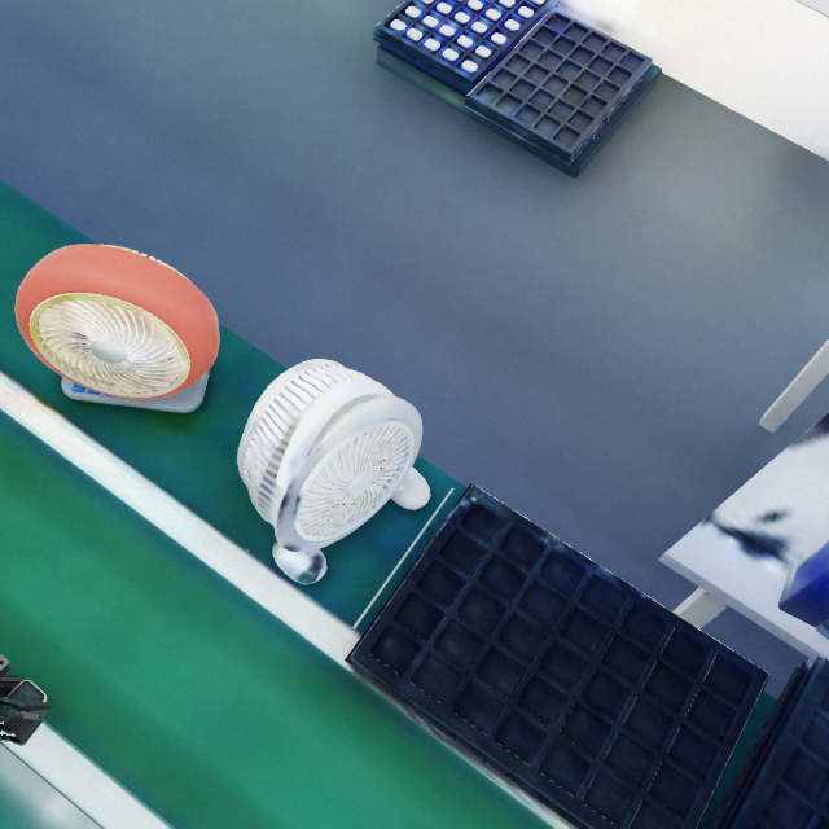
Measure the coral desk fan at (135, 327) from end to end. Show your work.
Real size: about 25.0 cm
Edge pixels: (15, 312), (220, 338)
Size in pixels = sqrt((220 - 15)^2 + (338 - 312)^2) = 207 px
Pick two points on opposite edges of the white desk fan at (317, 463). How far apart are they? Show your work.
Real size: about 22.1 cm
Edge pixels: (256, 507), (406, 401)
Size in pixels = sqrt((406 - 256)^2 + (507 - 401)^2) = 184 px
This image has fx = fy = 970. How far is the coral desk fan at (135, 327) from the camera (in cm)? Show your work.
Distance from the camera = focal length * real size / size in pixels = 970 * 25.0 / 207 = 117.1 cm
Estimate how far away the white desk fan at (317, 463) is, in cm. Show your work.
Distance from the camera = focal length * real size / size in pixels = 970 * 22.1 / 184 = 116.5 cm
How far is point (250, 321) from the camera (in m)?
2.299
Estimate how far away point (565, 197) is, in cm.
257.1
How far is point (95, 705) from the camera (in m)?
1.152
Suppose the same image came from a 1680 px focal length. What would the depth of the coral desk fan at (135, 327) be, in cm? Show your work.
Distance from the camera = focal length * real size / size in pixels = 1680 * 25.0 / 207 = 202.9 cm
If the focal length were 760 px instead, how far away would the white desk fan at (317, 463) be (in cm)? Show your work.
Distance from the camera = focal length * real size / size in pixels = 760 * 22.1 / 184 = 91.3 cm
